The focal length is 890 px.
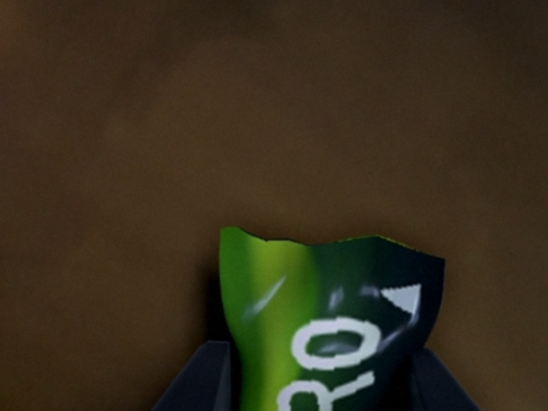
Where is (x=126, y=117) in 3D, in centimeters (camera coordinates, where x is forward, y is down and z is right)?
(11.6, -1.1, -1.9)

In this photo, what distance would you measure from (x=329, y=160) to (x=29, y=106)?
39 mm

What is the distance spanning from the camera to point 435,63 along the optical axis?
11.4cm

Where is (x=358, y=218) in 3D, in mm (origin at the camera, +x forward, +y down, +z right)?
(118, 2, 11)

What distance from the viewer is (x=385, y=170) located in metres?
0.12

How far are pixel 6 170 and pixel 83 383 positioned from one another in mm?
30

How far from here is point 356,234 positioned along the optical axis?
118 millimetres

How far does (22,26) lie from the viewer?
4.47 inches

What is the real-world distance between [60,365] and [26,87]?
0.122 ft

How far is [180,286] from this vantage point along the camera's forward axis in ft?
0.39

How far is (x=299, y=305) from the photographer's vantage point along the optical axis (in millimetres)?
104

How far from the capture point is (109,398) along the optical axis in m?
0.12

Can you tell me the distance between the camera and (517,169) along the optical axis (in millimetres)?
117

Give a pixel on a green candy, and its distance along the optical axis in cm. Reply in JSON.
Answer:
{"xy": [362, 322], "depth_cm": 10.3}

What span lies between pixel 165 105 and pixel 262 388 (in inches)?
1.50
